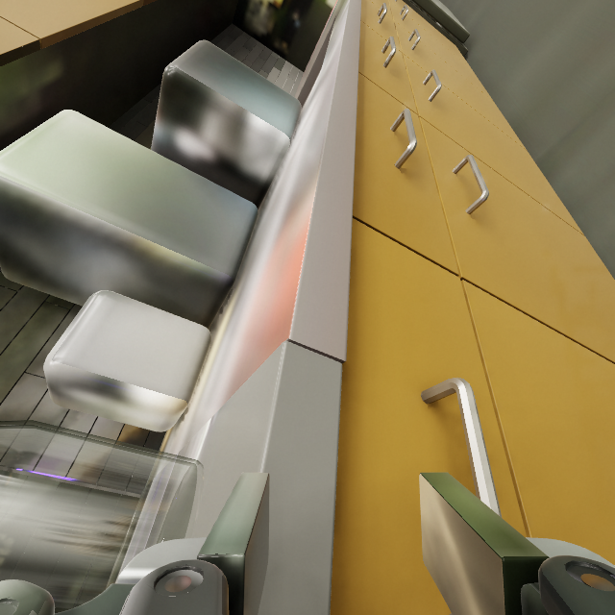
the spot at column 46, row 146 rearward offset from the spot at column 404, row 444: 32.6 centimetres
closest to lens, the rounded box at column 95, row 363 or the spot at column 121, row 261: the rounded box at column 95, row 363
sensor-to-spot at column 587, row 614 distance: 3.5 centimetres
